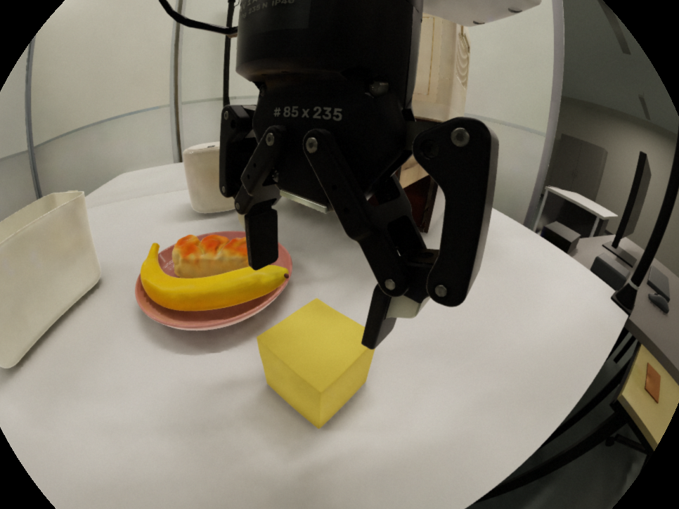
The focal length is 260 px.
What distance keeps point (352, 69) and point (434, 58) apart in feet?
1.324

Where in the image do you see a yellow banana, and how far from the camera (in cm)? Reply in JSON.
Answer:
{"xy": [152, 280], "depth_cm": 22.7}

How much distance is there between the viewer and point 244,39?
0.199ft

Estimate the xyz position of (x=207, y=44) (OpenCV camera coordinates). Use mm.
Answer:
(-633, -1025, 838)

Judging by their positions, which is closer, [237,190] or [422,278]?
[422,278]

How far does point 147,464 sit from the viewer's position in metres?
0.104

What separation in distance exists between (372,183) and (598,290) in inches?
23.42

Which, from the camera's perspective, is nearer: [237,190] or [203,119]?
[237,190]

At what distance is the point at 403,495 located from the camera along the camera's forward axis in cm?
11.4

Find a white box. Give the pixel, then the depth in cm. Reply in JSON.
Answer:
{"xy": [57, 233], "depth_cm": 17.3}

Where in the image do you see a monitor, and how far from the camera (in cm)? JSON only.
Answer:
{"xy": [622, 230], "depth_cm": 51.2}

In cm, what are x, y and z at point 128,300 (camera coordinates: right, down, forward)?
(-26.8, 5.7, 24.6)

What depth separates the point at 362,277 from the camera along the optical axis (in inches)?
13.21

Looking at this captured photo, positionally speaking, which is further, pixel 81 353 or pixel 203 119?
pixel 203 119

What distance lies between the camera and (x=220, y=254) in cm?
27.0

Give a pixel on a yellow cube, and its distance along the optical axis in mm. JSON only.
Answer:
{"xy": [318, 374], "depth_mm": 139}

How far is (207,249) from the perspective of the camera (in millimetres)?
275

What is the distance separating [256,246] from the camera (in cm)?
15.8

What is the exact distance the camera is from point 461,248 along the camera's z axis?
0.070m

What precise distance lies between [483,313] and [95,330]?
475 millimetres

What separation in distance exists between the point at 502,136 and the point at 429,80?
769 millimetres
